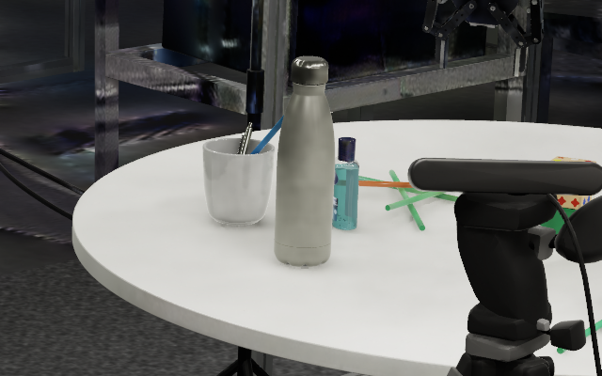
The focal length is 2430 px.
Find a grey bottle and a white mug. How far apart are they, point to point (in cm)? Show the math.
Grey bottle: at (311, 129), depth ~ 289.8 cm
White mug: at (229, 189), depth ~ 308.7 cm
Offset across the image ~ 12.7 cm
Depth offset = 308.7 - 289.8 = 18.9 cm
Total distance = sqrt(offset across the image**2 + depth offset**2) = sqrt(12.7**2 + 18.9**2) = 22.8 cm
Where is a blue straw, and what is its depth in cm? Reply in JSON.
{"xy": [275, 130], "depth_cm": 306.1}
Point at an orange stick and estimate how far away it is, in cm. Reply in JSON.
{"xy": [400, 184], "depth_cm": 327.2}
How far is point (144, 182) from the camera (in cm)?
330.4
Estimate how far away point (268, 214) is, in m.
3.170
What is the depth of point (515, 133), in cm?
367.3
